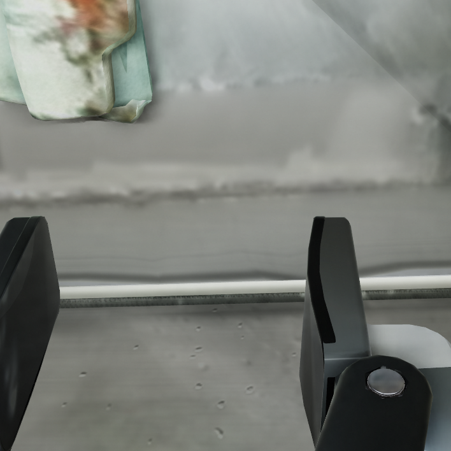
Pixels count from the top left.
The gap between the jaw tips and pixel <91, 199> is about 238 millimeters.
From the fingertips, the distance to pixel <245, 325> comes to 216 millimeters.
